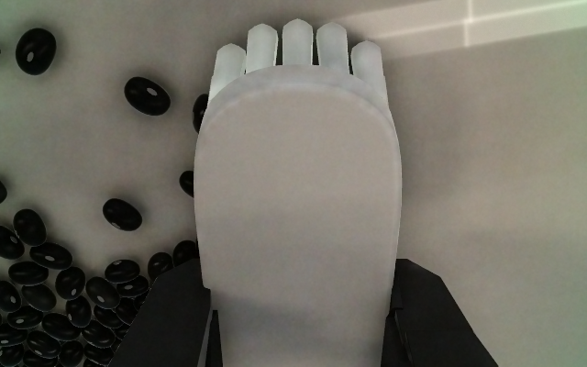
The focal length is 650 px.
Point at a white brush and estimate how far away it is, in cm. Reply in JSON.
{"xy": [310, 283], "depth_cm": 12.0}
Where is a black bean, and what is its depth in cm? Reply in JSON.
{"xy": [27, 272], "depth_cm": 15.0}
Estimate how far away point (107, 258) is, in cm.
15.3
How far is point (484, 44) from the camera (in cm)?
12.2
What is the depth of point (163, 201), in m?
0.14
